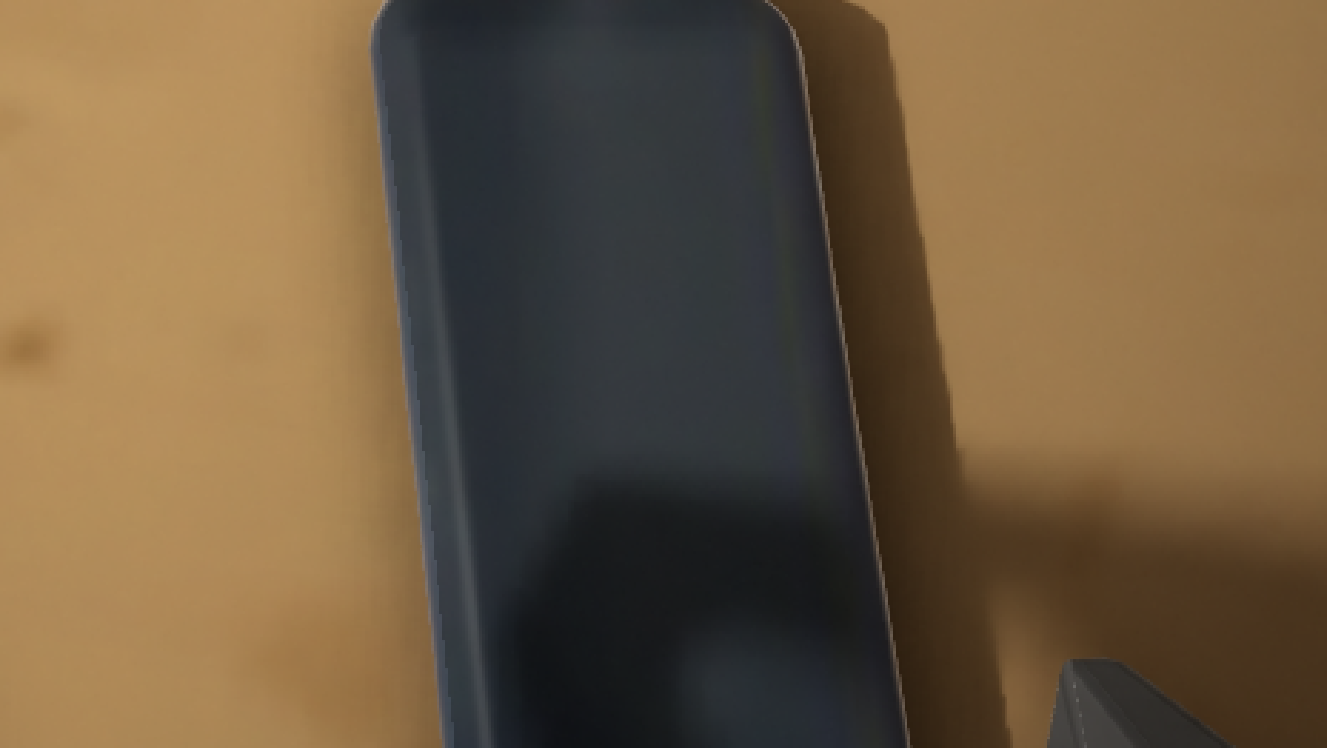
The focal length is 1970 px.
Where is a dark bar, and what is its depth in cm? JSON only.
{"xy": [580, 355], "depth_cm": 15.7}
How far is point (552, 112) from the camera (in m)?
0.161
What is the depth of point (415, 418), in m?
0.158
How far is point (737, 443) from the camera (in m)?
0.155
